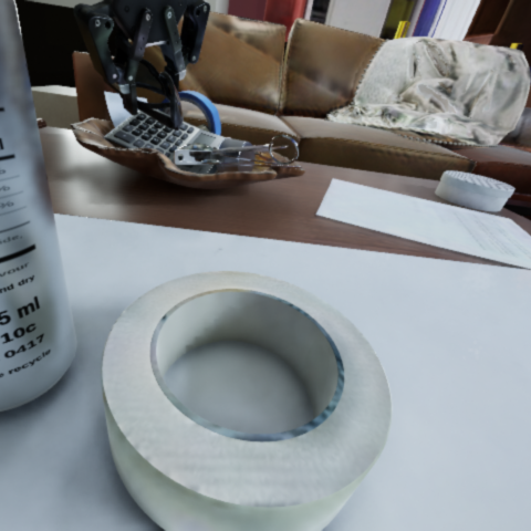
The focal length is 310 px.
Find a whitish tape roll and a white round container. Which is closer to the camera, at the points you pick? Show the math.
Whitish tape roll: pixel (160, 446), depth ≈ 9.2 cm
White round container: pixel (486, 204), depth ≈ 50.1 cm
Comparison: 9.2 < 50.1
Closer: whitish tape roll
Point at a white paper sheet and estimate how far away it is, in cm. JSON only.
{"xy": [384, 217], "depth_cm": 41.4}
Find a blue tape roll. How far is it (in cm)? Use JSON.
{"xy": [214, 120], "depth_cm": 43.6}
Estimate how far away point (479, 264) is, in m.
0.32
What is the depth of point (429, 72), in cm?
140.7
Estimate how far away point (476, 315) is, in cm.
23.7
